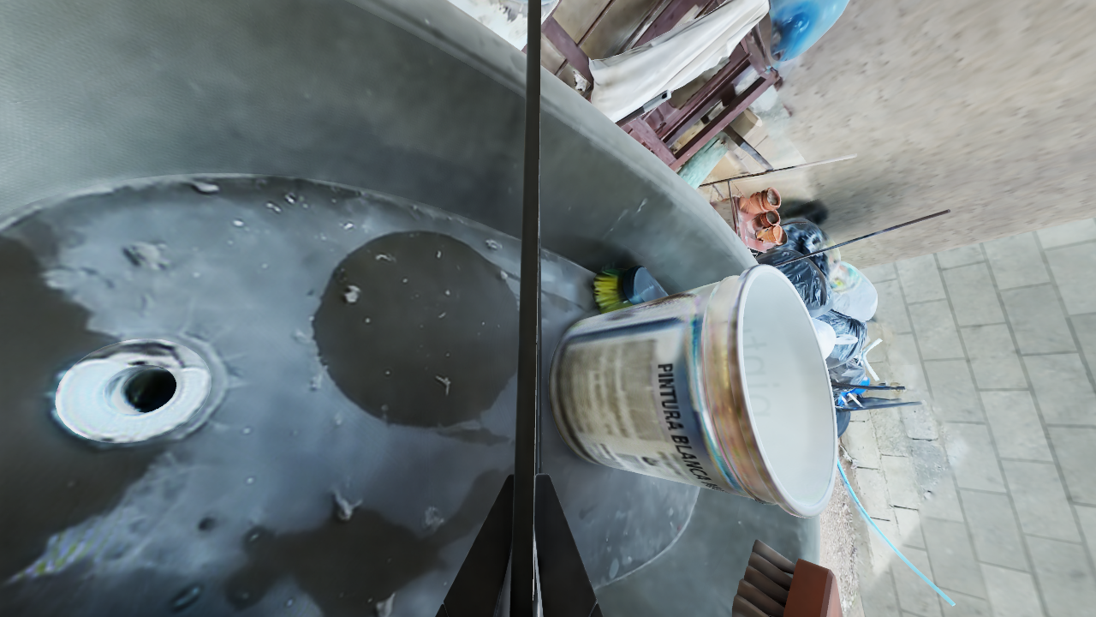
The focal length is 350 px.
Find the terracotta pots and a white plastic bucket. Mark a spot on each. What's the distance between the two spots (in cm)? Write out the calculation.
Terracotta pots: pixel (759, 199), depth ≈ 142.6 cm
White plastic bucket: pixel (729, 386), depth ≈ 20.9 cm
Gap across the image ≈ 91.4 cm
Depth gap = 142.6 − 20.9 = 121.7 cm
Distance = √(gap across the image² + depth gap²) = √(91.4² + 121.7²) = 152.2 cm
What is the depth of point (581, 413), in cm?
31.2
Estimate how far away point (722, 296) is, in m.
0.243
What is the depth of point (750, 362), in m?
0.351
